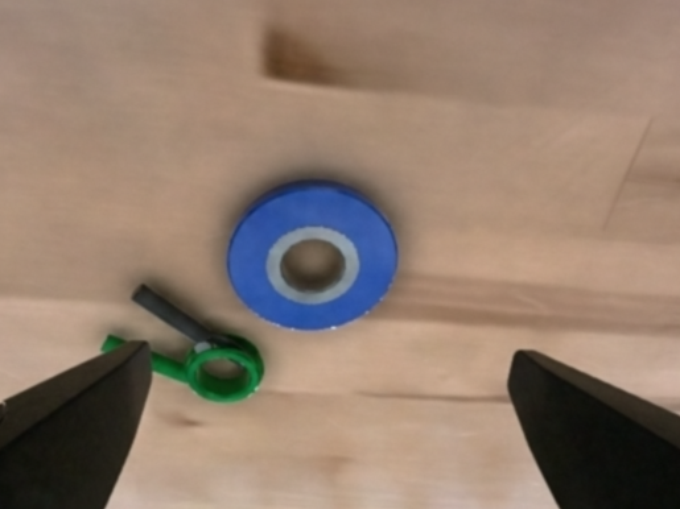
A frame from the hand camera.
[INFO] camera-to-spot at [205, 7] distance: 13.7 centimeters
[INFO] camera-to-spot at [417, 177] distance: 17.3 centimeters
[INFO] camera-to-spot at [255, 359] distance: 20.4 centimeters
[INFO] camera-to-collar at [234, 354] distance: 19.2 centimeters
[INFO] camera-to-blue plate at [351, 212] distance: 16.7 centimeters
[INFO] camera-to-spot at [421, 152] distance: 16.8 centimeters
